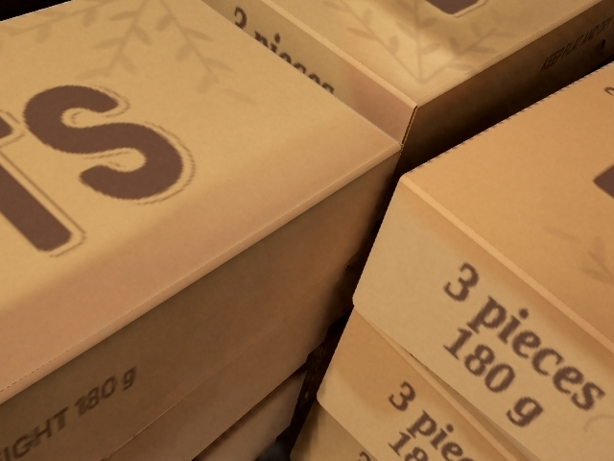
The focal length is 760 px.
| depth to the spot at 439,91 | 20.4 centimeters |
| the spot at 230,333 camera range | 17.7 centimeters |
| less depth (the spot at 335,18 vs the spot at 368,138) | The spot at 368,138 |
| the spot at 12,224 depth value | 14.7 centimeters |
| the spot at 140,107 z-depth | 17.9 centimeters |
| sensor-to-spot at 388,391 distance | 22.3 centimeters |
